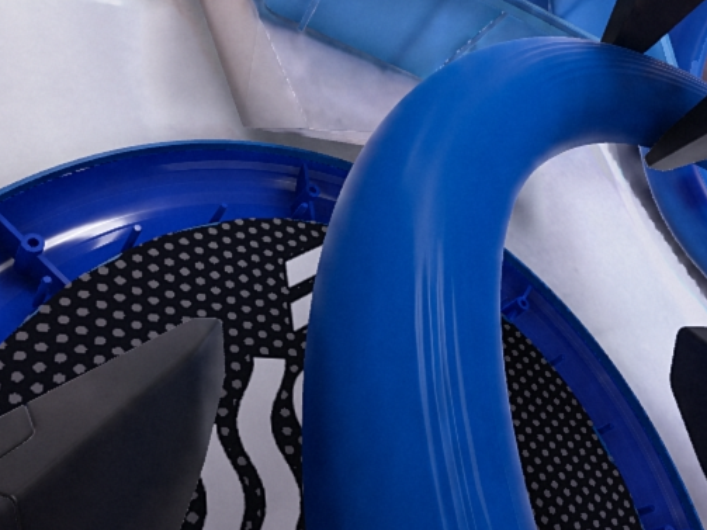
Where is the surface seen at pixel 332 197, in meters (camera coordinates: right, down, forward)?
(-0.009, -0.028, 0.292)

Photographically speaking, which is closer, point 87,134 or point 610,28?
point 610,28

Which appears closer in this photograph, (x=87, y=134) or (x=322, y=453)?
(x=322, y=453)

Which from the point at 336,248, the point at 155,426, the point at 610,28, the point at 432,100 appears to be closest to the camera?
the point at 155,426

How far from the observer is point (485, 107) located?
0.503 feet

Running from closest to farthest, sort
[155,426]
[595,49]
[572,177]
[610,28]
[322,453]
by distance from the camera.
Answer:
[155,426]
[322,453]
[595,49]
[610,28]
[572,177]

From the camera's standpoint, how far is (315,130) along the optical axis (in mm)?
282

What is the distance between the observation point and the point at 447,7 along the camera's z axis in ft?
0.908

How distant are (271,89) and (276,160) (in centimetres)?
3.3

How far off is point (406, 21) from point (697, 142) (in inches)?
5.22

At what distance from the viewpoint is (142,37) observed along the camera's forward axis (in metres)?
0.293

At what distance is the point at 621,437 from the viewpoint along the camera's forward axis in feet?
0.991

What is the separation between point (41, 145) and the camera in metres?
0.243

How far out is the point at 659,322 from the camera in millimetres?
373

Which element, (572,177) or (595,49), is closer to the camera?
(595,49)

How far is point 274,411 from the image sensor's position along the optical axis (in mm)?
215

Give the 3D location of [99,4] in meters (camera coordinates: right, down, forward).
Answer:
(-0.105, -0.108, 0.290)

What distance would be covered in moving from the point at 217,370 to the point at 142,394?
0.027 meters

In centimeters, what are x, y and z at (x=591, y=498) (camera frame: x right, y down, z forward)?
(8.6, 8.4, 25.9)

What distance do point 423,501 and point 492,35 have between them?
23.8 centimetres

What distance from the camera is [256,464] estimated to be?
20.4cm

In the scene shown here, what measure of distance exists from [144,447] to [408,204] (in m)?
0.064

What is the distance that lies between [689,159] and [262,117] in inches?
6.44
